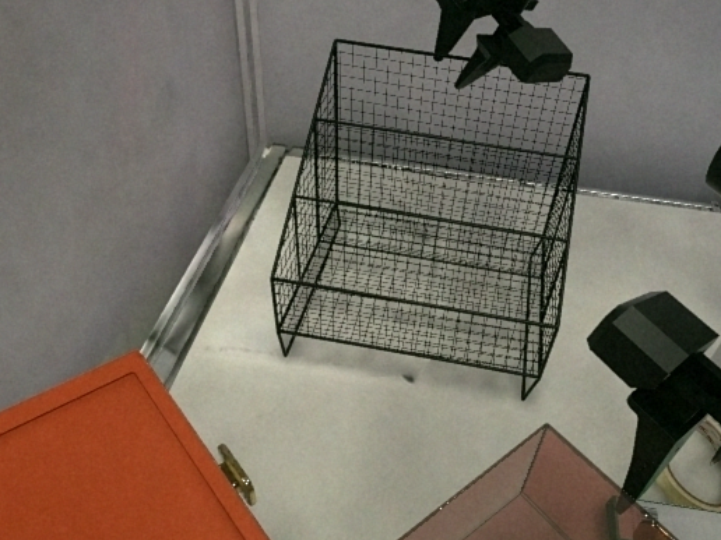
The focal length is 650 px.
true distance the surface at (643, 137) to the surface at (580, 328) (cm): 36.9
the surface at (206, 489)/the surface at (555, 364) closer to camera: surface at (206, 489)
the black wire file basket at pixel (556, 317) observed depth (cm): 55.3
